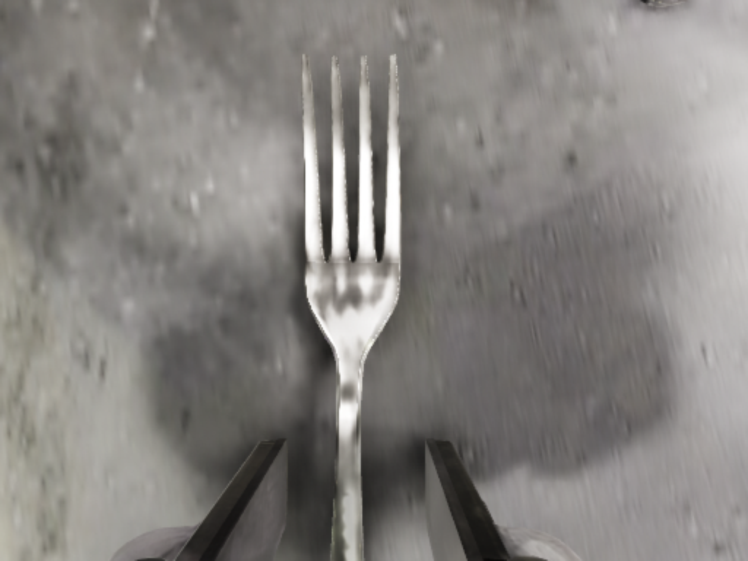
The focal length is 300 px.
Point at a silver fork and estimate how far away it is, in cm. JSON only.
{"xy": [365, 284], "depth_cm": 7.9}
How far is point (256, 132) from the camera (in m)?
0.083
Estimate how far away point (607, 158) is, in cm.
8.2
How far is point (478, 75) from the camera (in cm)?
8.3
